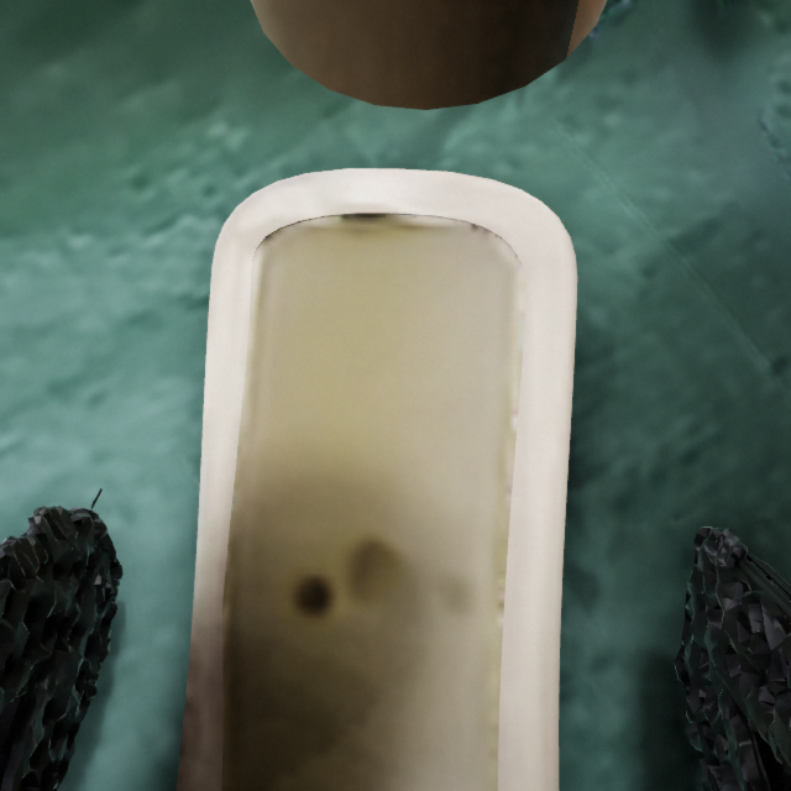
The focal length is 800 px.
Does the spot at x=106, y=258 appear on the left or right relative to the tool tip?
left
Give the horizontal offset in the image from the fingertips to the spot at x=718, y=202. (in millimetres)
50 to the right
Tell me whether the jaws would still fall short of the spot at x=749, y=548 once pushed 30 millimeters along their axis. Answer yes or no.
No
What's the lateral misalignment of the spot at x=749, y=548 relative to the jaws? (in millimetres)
49 to the right
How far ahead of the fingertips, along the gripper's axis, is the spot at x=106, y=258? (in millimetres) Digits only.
47
